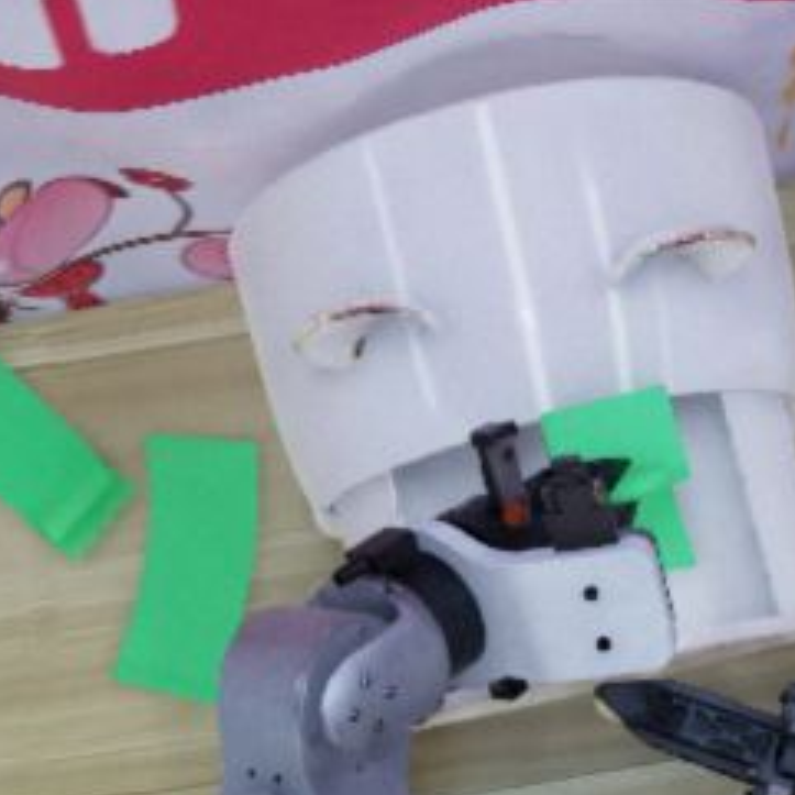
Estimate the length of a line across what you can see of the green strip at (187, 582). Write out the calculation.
Actual size: about 14.0 cm
Edges: (172, 695), (208, 438)
Size in the image = sqrt((208 - 172)^2 + (695 - 438)^2) = 260 px
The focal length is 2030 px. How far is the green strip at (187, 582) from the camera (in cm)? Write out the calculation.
Depth = focal length * actual size / size in the image = 2030 * 14.0 / 260 = 109.3 cm
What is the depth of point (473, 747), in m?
1.072
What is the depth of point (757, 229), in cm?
91.0
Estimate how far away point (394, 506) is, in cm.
88.3
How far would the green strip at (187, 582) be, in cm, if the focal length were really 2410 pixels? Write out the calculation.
Depth = focal length * actual size / size in the image = 2410 * 14.0 / 260 = 129.8 cm
